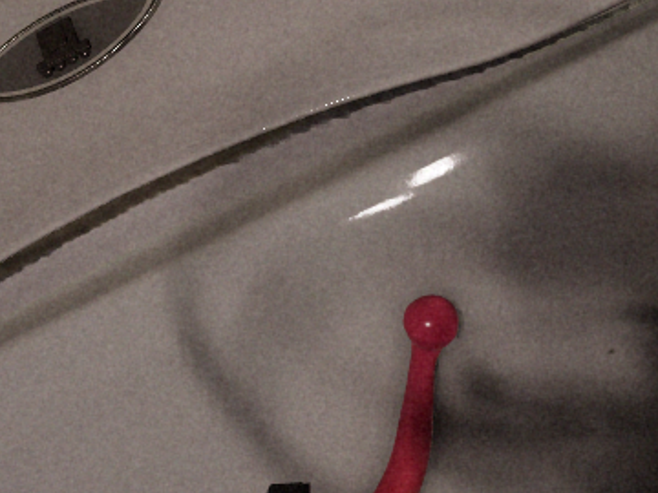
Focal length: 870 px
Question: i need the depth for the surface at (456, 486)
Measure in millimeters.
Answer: Close to 351 millimeters.

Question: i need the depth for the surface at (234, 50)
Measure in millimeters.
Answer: Close to 339 millimeters.

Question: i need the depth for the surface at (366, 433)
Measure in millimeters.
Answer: Close to 345 millimeters.

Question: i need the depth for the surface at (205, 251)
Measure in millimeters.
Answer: Close to 334 millimeters.

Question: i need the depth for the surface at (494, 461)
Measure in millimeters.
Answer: Close to 346 millimeters.

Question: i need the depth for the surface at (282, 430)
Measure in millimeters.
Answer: Close to 347 millimeters.

